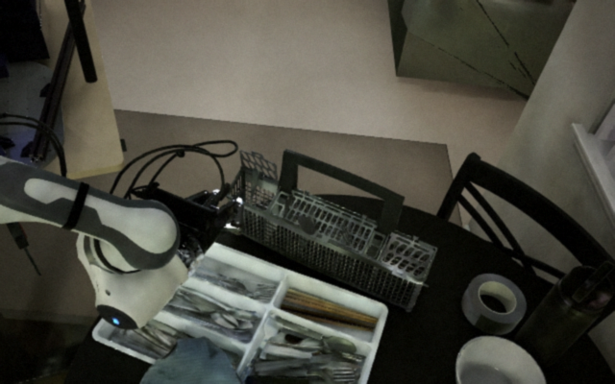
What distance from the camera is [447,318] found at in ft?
3.569

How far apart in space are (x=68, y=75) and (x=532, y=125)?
54.71 inches

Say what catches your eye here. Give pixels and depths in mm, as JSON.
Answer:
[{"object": "dark water bottle", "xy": [583, 287], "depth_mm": 853}, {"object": "grey tape roll", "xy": [489, 324], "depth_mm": 1046}, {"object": "white cutlery tray", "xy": [262, 272], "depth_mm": 1106}, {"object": "grey dishwasher cutlery basket", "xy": [275, 186], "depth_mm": 1123}]

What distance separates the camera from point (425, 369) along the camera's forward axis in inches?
39.53

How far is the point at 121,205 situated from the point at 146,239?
58 millimetres

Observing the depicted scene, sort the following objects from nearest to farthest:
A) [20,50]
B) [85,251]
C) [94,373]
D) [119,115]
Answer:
[85,251]
[94,373]
[20,50]
[119,115]

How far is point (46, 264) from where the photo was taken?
1936mm

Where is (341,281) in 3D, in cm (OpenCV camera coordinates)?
(7.5, 19.7, 112.9)

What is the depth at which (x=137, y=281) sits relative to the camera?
796 mm

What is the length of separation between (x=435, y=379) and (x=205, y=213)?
1.799ft

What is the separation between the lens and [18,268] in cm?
191.4

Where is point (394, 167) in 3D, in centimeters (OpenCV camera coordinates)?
(42.0, -11.8, 248.3)

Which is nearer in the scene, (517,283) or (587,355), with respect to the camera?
(587,355)

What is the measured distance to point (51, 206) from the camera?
65.3cm

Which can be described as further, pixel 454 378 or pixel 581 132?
pixel 581 132

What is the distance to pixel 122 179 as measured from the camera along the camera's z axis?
227.4 cm

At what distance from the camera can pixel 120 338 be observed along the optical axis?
0.979 meters

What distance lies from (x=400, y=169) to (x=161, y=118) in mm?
1211
